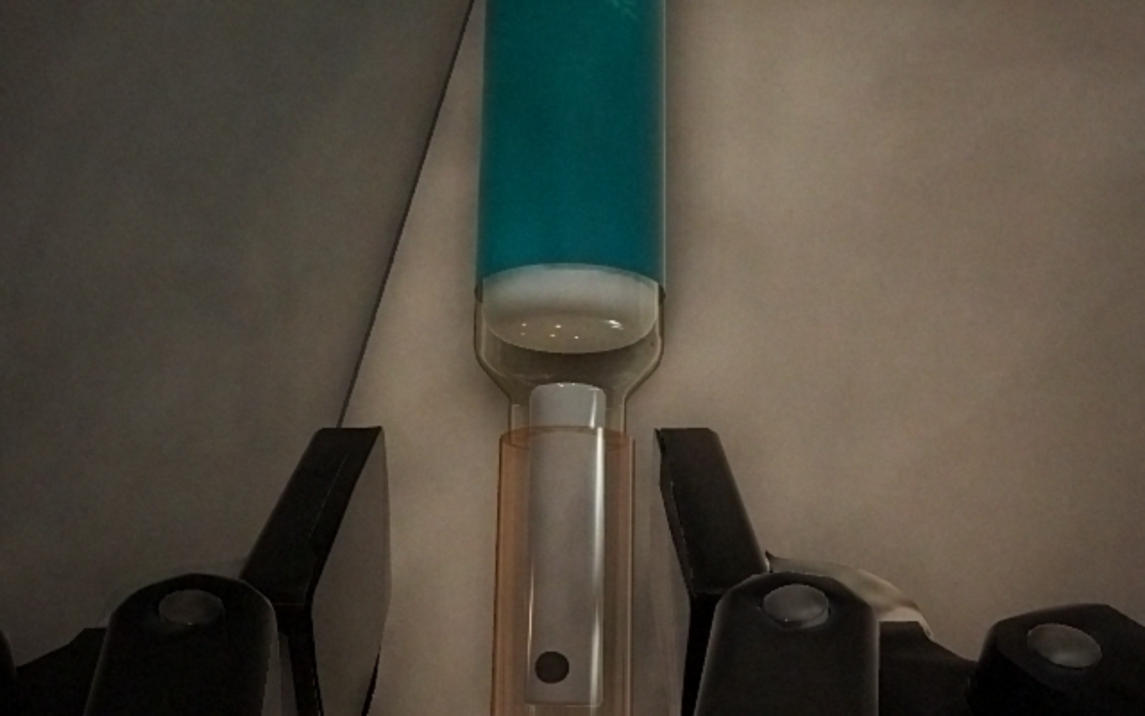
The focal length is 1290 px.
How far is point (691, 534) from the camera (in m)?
0.114
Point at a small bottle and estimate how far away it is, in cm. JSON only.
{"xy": [546, 190], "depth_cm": 15.0}
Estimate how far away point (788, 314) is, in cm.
16.1
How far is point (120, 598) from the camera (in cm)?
10.9
